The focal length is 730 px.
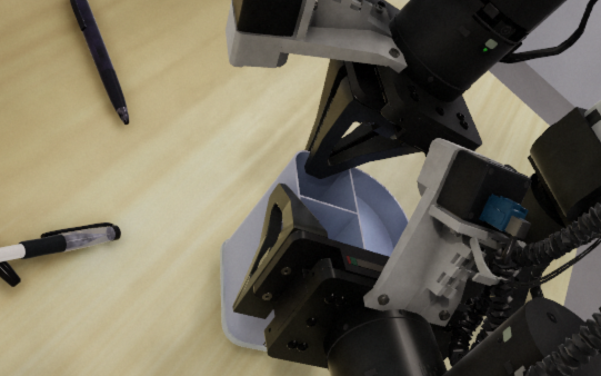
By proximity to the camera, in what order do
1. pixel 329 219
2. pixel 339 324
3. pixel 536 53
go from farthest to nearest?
pixel 329 219, pixel 536 53, pixel 339 324

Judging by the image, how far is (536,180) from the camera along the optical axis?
25.75 inches

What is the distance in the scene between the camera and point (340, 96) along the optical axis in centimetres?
40.3

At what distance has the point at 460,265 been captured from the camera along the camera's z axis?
1.123 ft

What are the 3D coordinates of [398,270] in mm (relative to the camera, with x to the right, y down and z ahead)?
(47, 40, 354)

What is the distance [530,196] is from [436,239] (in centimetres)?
31.3

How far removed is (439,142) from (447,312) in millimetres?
86

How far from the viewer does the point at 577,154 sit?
58.3 cm

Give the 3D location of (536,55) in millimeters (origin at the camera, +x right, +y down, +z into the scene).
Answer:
(131, -74, 407)

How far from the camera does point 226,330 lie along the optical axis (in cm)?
45.7

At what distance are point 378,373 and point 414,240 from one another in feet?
0.212

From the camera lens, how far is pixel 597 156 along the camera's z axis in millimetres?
570

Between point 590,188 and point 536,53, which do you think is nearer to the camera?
point 536,53

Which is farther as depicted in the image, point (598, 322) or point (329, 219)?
point (329, 219)

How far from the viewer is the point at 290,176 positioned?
43.7 cm

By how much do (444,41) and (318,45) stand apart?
2.54 inches

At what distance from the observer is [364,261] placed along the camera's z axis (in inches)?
14.49
